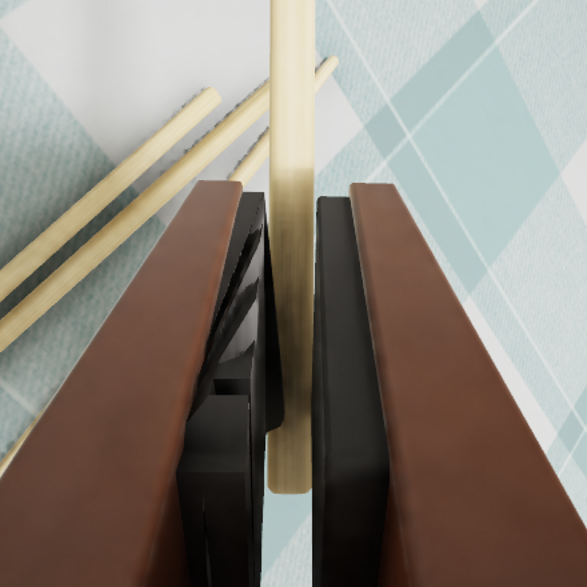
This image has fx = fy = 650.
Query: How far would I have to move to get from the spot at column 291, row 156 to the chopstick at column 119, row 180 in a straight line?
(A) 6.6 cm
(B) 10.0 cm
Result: B
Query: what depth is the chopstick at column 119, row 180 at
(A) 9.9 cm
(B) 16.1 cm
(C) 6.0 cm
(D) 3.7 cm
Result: B
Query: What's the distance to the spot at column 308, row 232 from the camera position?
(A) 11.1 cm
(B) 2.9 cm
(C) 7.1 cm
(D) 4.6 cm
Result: C
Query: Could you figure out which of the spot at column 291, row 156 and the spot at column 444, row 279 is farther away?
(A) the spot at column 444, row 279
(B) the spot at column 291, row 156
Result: B
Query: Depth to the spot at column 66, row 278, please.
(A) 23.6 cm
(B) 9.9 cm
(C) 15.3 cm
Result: C
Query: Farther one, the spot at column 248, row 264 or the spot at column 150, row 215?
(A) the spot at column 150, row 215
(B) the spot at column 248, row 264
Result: A
